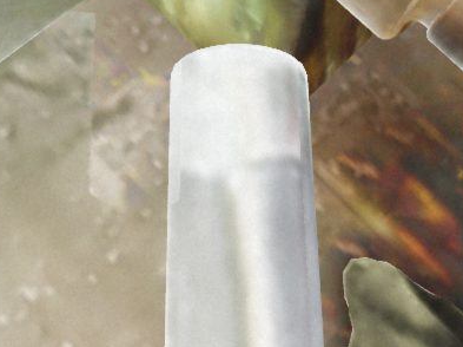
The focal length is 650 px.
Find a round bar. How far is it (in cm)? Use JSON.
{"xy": [229, 235], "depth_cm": 8.8}
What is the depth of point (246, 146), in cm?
9.2
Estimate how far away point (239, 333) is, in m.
0.083
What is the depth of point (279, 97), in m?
0.097
